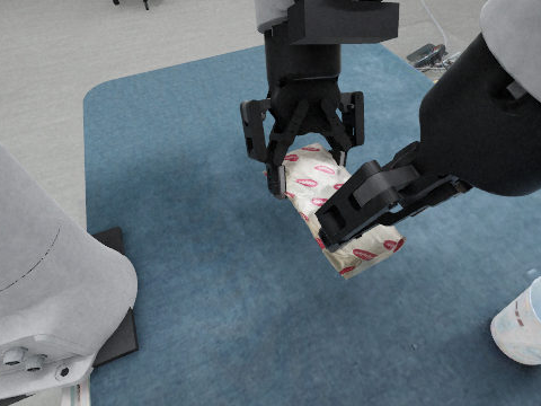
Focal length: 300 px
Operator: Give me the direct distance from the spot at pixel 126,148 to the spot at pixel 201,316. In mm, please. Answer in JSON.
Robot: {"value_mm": 337}
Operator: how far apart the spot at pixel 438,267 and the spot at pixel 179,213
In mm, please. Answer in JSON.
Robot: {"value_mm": 355}
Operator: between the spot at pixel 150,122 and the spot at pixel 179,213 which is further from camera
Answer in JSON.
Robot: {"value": "spot at pixel 150,122"}
